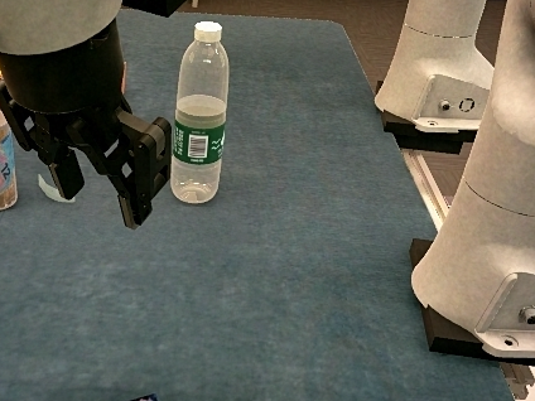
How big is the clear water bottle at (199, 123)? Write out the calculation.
Actual size: about 20.7 cm
Endpoints: (193, 202), (206, 43)
Size in the image = sqrt((206 - 193)^2 + (202 - 43)^2) = 160 px
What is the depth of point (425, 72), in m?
1.040
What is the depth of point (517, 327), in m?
0.668
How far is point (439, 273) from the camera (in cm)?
69.4
